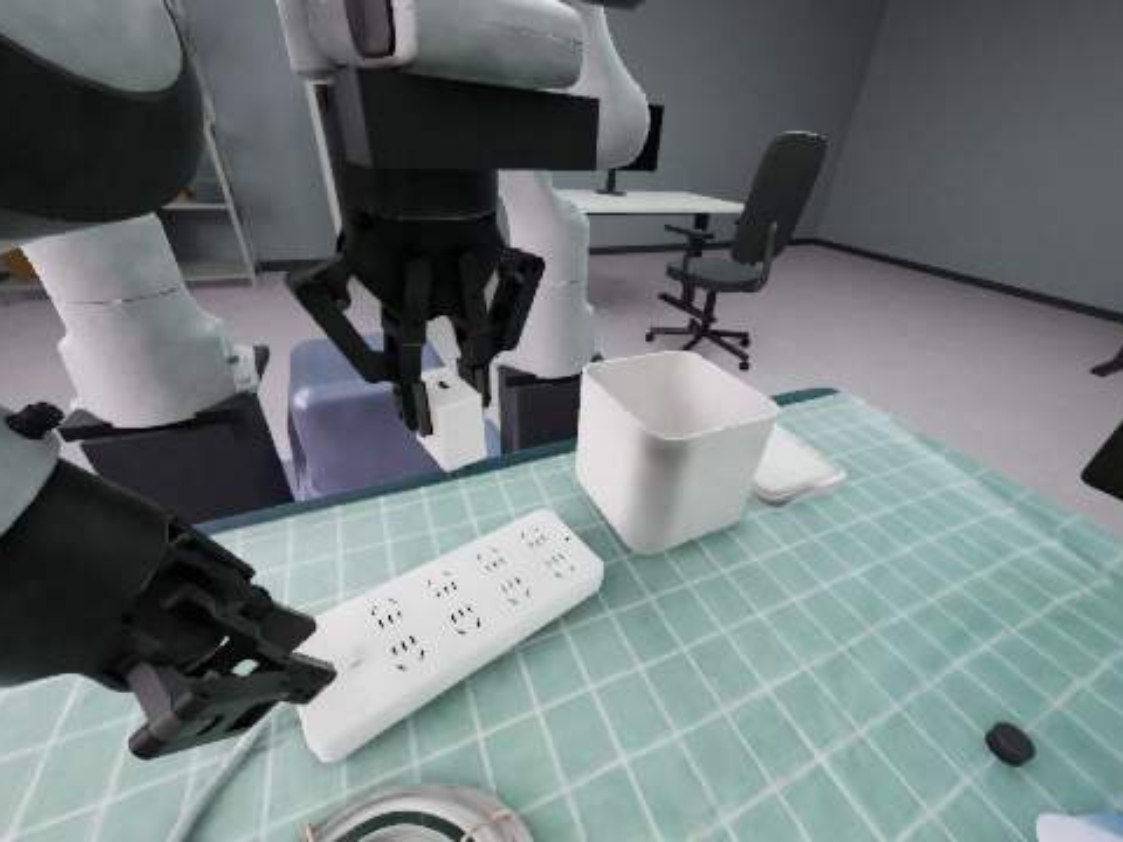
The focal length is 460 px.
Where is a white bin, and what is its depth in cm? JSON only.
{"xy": [672, 443], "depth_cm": 35.9}
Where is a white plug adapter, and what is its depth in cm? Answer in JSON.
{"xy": [457, 445], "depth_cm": 28.0}
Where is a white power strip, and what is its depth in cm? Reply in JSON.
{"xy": [429, 630], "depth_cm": 32.5}
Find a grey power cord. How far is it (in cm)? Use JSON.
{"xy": [202, 796], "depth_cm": 25.5}
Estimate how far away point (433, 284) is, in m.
0.239
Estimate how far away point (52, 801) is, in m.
0.254
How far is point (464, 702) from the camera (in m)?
0.311
